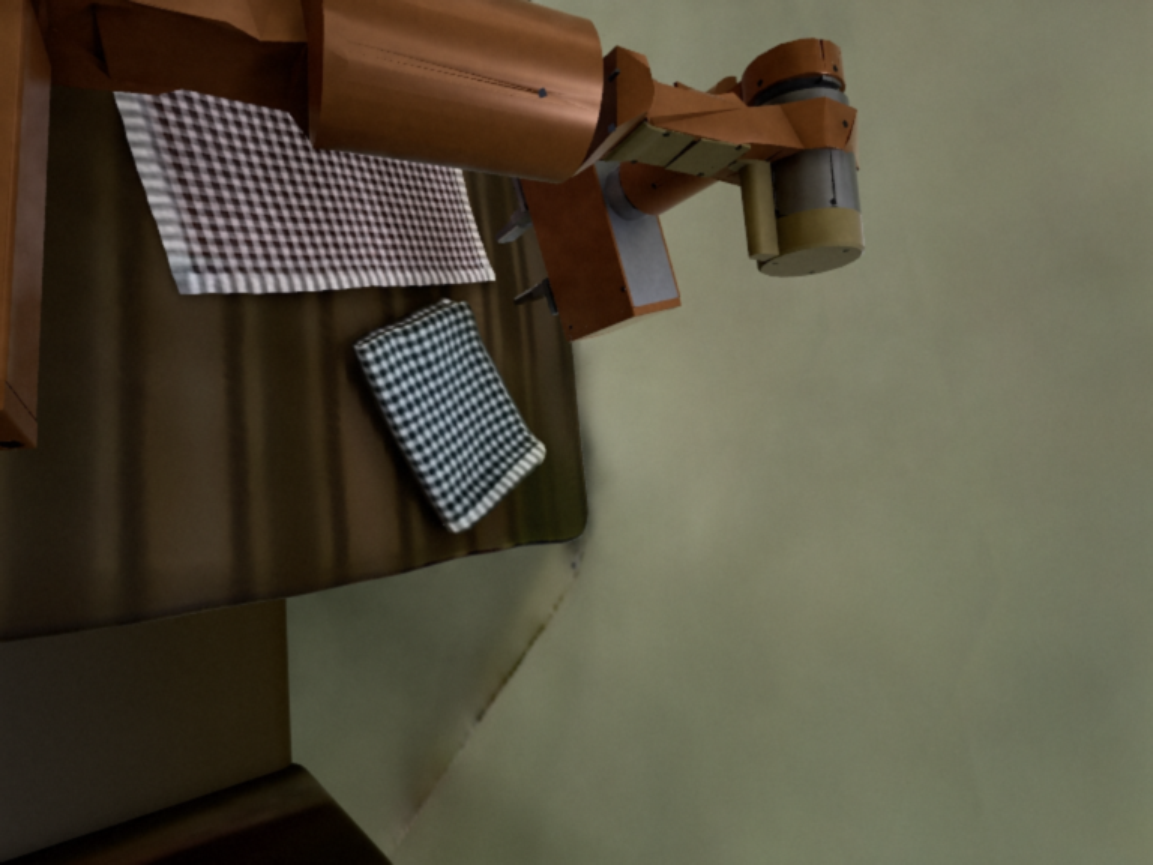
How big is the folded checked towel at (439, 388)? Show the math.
Actual size ≈ 16.4 cm
Edge pixels: (401, 315), (499, 501)
Apparent size = √((499 - 401)² + (501 - 315)²) = 210 px
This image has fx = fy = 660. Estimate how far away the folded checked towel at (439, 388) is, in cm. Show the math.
Depth = focal length · actual size / apparent size = 660 · 16.4 / 210 = 51.5 cm
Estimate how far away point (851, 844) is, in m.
0.56
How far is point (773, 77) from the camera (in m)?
0.30
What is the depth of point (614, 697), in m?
0.70
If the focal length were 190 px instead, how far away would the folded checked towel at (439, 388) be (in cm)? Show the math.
Depth = focal length · actual size / apparent size = 190 · 16.4 / 210 = 14.8 cm
